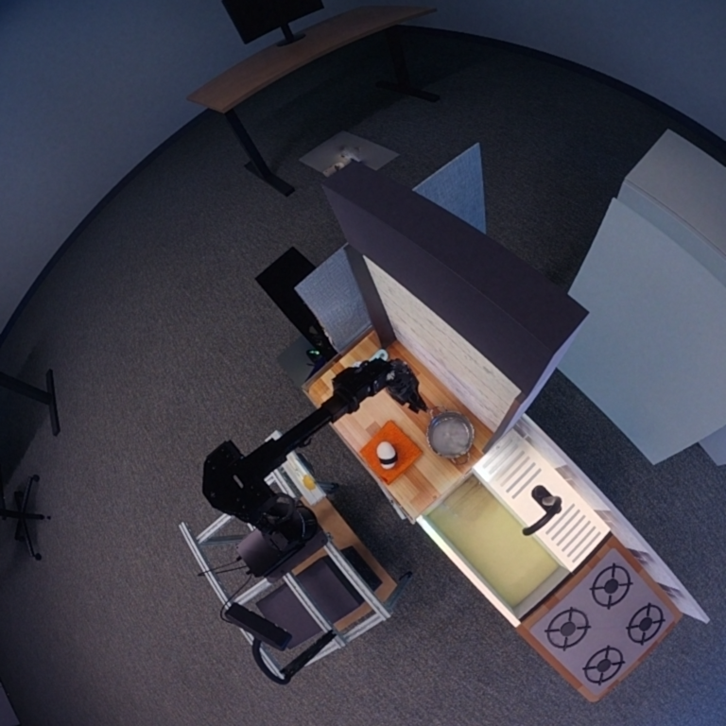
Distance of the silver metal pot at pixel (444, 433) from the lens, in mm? 720 mm
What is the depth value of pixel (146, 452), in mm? 1544 mm
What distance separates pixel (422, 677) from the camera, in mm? 901 mm
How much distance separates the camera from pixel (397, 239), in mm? 360 mm
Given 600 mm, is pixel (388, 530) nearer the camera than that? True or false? false
